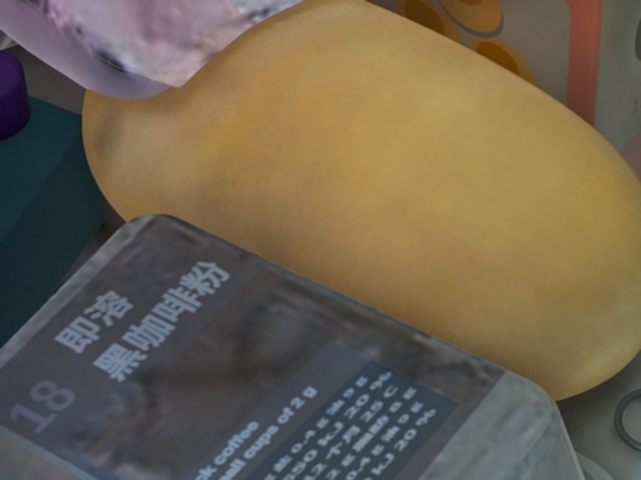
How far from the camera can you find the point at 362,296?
640mm

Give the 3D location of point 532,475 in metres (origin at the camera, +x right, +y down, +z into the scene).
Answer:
(0.056, 0.062, 0.599)

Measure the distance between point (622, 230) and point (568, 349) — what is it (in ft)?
0.127

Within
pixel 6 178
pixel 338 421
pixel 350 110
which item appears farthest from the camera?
pixel 6 178

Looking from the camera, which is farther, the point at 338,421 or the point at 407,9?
the point at 407,9

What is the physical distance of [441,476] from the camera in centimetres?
59.2

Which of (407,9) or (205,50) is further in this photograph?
(407,9)

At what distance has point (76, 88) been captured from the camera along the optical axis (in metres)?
0.784

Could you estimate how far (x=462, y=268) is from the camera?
62.6 centimetres

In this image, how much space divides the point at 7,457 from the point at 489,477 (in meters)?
0.128

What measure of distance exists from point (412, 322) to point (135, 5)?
0.406 feet

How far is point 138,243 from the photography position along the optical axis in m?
0.654

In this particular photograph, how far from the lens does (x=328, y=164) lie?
0.641 m

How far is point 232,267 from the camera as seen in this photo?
2.121 feet

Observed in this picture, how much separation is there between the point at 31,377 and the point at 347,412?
0.286 feet

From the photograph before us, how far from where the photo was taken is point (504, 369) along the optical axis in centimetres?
61.6

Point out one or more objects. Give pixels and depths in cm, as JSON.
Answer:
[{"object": "small ring", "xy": [631, 397], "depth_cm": 67.6}]

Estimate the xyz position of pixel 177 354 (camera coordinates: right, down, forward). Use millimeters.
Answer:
(-39, 31, 625)
